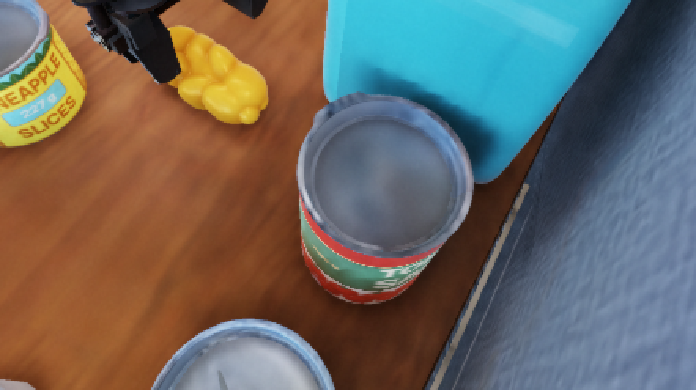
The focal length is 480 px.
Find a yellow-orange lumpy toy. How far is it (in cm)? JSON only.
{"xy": [213, 82], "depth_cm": 27.0}
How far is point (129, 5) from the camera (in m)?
0.188
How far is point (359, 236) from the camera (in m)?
0.173
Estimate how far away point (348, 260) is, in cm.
17.5
